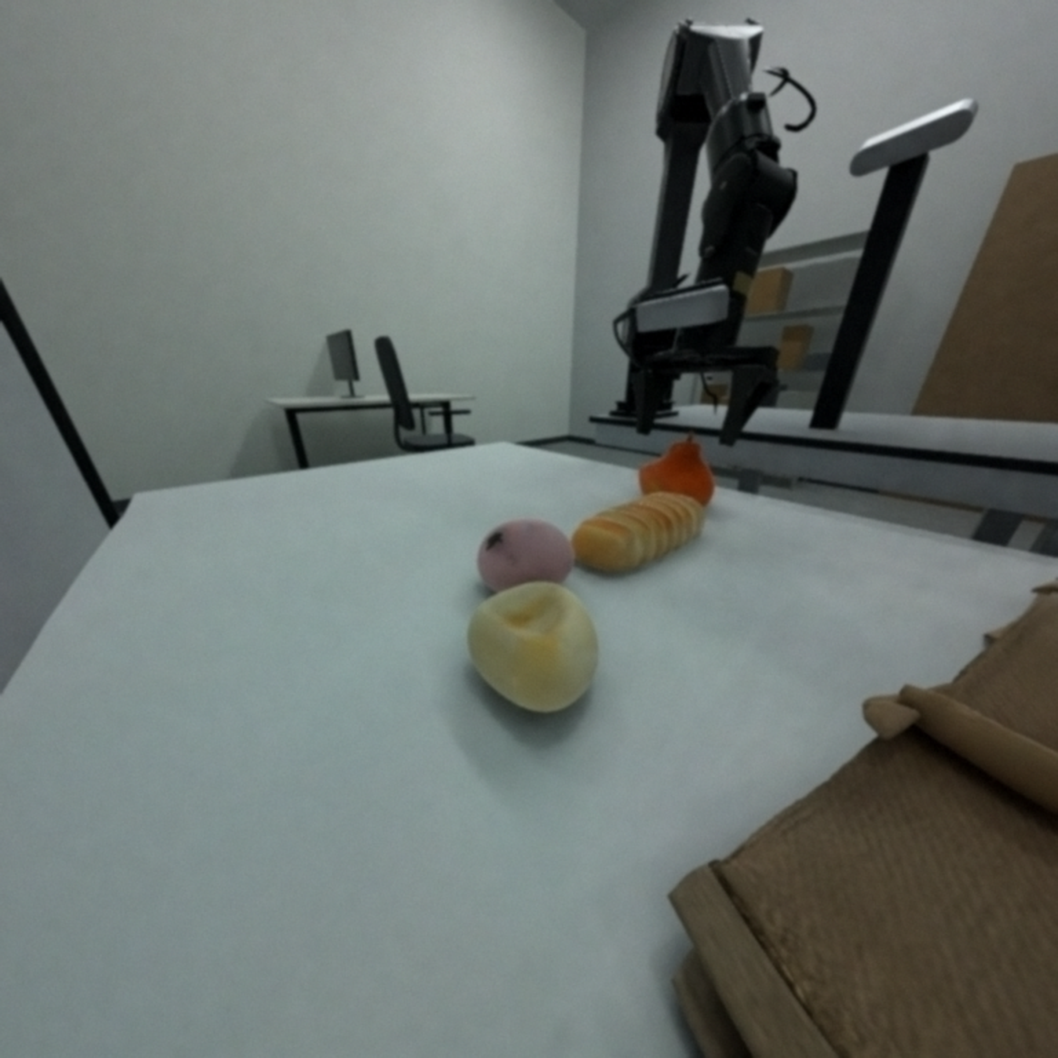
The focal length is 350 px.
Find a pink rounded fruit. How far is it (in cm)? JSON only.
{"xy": [503, 551], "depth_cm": 23.6}
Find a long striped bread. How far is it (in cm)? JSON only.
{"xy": [663, 533], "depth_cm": 29.2}
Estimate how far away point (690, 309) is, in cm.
30.7
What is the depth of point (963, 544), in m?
0.332
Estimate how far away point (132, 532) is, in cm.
35.7
